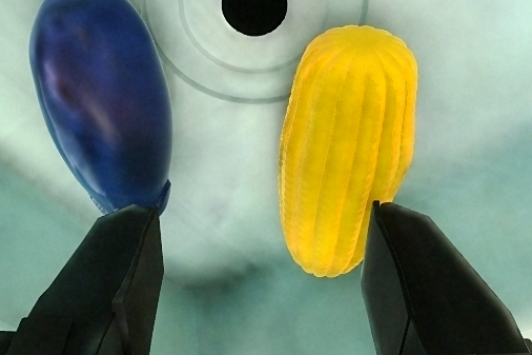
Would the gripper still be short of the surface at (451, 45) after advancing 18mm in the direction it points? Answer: Yes.
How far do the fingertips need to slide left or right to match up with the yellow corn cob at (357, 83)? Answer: Right 21mm.
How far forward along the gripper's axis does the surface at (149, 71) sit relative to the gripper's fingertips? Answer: About 19mm.
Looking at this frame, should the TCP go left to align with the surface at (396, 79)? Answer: No.
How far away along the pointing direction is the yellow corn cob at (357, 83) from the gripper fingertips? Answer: About 12mm.
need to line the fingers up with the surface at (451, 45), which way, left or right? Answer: Right.
